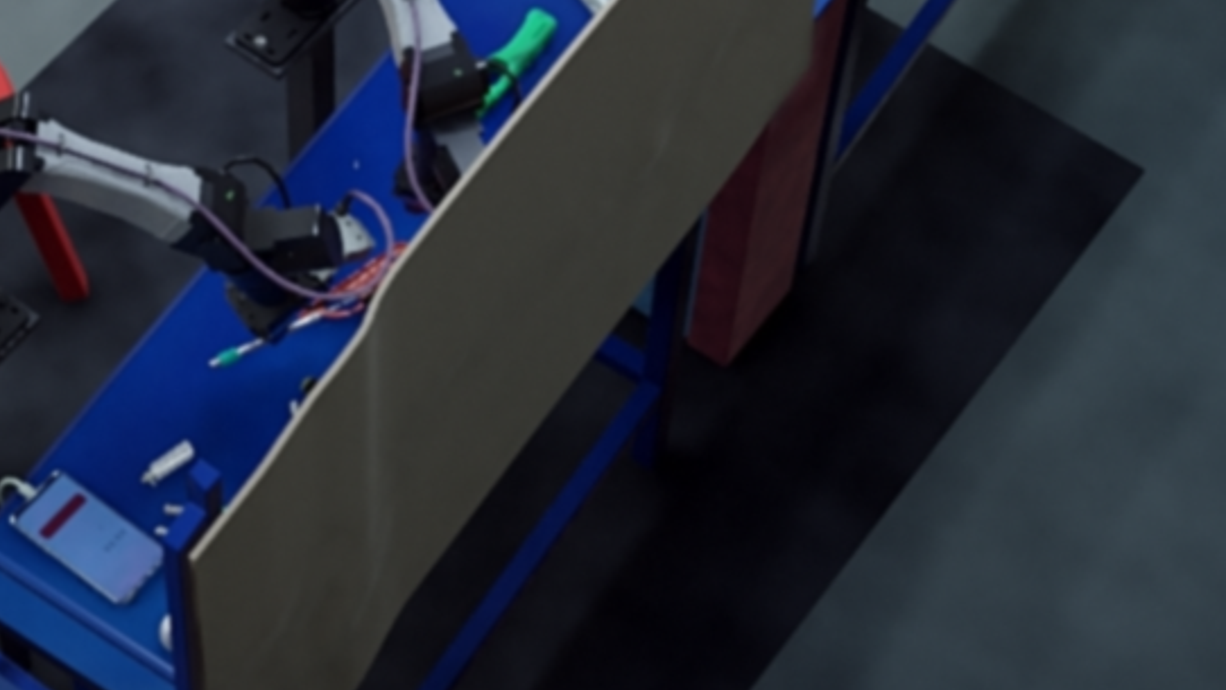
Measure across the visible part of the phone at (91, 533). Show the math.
Real span ~ 7.7 cm
Opposite edges: (66, 567), (110, 509)
Span in pixels = sqrt((110 - 66)**2 + (567 - 509)**2) = 73 px
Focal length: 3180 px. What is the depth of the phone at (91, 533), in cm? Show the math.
Depth = focal length * real span / span in pixels = 3180 * 7.7 / 73 = 335.4 cm
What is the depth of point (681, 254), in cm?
379.4
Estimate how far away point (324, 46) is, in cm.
377.5
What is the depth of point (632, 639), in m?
4.073
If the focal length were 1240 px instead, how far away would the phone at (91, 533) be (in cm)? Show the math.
Depth = focal length * real span / span in pixels = 1240 * 7.7 / 73 = 130.8 cm
